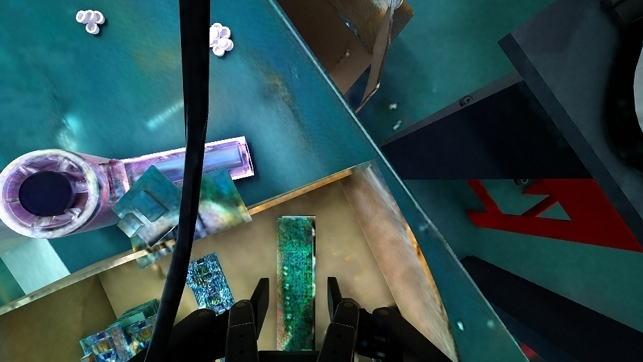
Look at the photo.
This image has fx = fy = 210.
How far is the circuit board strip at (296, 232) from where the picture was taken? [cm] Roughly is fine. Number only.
18
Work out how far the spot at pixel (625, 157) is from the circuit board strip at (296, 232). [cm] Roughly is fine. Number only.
27
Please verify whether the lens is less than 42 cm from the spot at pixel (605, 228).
nope
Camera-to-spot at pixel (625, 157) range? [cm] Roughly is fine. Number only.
18
